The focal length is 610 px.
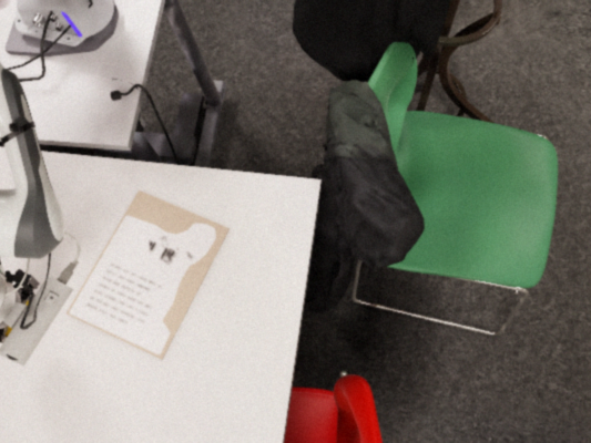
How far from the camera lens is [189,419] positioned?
112.3 centimetres

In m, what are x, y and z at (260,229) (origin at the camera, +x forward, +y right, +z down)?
(1.246, -0.072, 0.017)

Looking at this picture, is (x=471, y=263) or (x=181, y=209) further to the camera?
(x=471, y=263)

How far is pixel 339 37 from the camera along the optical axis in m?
1.471

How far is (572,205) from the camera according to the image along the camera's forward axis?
1988 millimetres

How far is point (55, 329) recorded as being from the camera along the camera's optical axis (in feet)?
3.936

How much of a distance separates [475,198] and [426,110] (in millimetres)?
680

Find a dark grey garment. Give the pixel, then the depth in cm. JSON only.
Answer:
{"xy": [355, 107], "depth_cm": 127.2}

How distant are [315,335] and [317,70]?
3.196ft

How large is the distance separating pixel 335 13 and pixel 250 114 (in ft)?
2.663

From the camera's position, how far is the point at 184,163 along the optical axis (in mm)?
2060

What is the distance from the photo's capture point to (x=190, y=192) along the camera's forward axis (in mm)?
1286

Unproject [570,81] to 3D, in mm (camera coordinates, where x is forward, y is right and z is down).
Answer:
(2154, 984, -502)

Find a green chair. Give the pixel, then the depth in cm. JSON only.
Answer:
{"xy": [496, 205], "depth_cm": 154.3}

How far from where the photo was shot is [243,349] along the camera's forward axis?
3.811 ft

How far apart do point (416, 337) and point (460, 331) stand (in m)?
0.138

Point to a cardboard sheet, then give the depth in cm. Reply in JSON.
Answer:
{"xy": [171, 256], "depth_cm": 123.4}

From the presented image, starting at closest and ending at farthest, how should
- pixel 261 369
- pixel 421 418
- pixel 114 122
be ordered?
pixel 261 369 < pixel 114 122 < pixel 421 418

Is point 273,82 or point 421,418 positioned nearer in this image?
point 421,418

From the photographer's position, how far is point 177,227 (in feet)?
4.120
